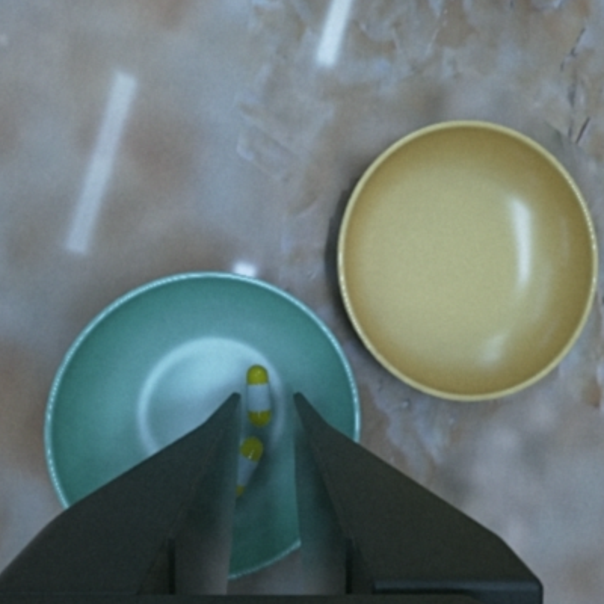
would the yellow round dish located at x=444, y=216 be more than 20 centimetres across
Yes or no? -> no
